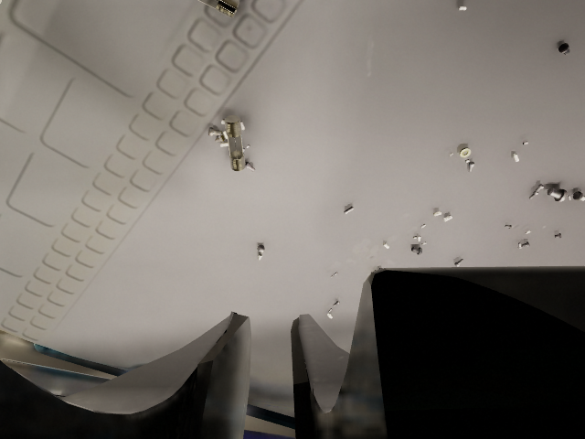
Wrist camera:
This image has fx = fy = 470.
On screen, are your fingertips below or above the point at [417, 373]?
above
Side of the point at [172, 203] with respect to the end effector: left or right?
left
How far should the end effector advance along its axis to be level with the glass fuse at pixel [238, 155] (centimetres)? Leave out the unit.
5.4
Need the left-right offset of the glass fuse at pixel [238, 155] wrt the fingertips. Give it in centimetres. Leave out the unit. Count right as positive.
-1.2
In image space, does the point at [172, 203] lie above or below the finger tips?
above
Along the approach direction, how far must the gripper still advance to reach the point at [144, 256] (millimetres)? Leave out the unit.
56
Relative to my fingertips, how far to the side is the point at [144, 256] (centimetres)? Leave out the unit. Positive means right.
-5.3
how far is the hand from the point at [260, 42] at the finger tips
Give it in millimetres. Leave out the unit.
78
